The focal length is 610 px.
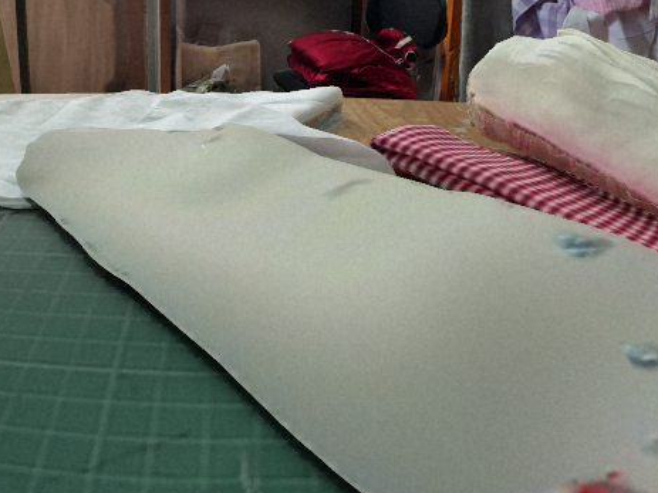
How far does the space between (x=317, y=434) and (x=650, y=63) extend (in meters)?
0.214

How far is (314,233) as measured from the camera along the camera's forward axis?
0.587ft

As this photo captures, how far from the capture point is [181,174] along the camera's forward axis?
0.206 m

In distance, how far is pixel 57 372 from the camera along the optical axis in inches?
4.70

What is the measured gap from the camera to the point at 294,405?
0.116 metres

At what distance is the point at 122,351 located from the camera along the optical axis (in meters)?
0.129

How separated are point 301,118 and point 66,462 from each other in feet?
0.689

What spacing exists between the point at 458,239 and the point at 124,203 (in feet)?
0.346

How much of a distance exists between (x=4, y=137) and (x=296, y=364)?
206 millimetres

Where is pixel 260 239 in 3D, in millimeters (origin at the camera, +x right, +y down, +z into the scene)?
(-20, -2, 173)

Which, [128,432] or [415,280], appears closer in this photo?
[128,432]

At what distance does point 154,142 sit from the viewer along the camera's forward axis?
0.789 ft

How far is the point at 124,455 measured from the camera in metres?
0.103

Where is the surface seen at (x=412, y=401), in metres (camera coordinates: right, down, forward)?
(0.017, 0.031, 0.119)

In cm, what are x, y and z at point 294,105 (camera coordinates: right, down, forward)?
(-1.6, -6.9, 29.0)

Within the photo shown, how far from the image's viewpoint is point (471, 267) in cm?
16.6

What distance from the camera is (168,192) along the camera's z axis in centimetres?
19.5

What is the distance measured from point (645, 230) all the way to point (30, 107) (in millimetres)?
301

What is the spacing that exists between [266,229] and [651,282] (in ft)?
0.380
